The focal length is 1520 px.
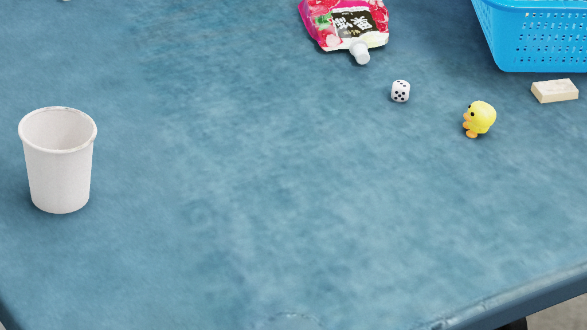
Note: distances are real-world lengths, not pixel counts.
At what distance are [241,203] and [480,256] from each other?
0.225m

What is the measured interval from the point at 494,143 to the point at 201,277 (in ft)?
1.191

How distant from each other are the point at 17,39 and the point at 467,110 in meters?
0.480

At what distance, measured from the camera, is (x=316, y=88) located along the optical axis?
1.571 m

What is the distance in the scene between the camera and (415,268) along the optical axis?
52.93 inches

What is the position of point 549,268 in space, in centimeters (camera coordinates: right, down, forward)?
(22.9, 9.3, 135.8)

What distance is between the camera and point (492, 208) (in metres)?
1.425

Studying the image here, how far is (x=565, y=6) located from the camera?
1.536 m

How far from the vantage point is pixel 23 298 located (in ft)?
4.187

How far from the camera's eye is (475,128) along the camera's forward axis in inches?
59.67

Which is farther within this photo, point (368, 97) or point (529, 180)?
point (368, 97)

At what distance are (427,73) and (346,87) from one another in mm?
94

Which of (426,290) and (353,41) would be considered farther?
(353,41)

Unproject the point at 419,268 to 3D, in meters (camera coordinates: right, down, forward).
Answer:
(0.112, 0.092, 1.345)

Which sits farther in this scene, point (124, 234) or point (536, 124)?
point (536, 124)

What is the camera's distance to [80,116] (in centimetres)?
137.3

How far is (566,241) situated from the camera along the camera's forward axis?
139.2cm
